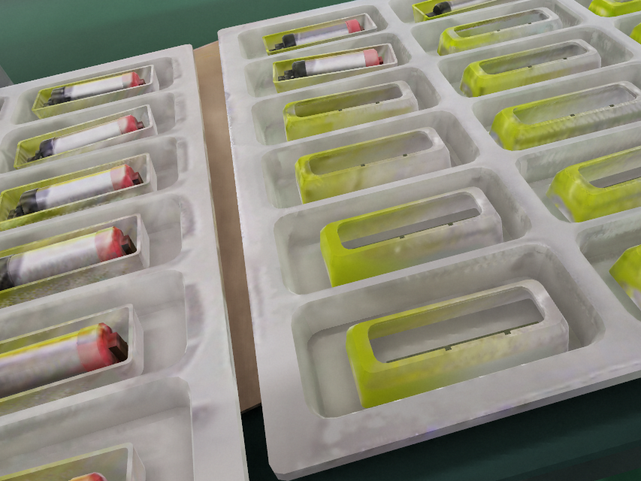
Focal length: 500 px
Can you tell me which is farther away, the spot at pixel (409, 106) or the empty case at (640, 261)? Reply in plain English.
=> The more distant is the spot at pixel (409, 106).
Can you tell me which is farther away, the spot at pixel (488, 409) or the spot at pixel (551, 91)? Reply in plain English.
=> The more distant is the spot at pixel (551, 91).
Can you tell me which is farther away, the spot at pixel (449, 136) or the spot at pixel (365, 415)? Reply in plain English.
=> The more distant is the spot at pixel (449, 136).
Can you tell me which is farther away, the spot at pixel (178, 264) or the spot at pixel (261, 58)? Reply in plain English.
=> The more distant is the spot at pixel (261, 58).
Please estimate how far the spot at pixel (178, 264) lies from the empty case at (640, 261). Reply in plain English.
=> ~17.8 cm
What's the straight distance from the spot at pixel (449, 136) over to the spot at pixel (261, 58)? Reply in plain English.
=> They're about 14.0 cm apart.
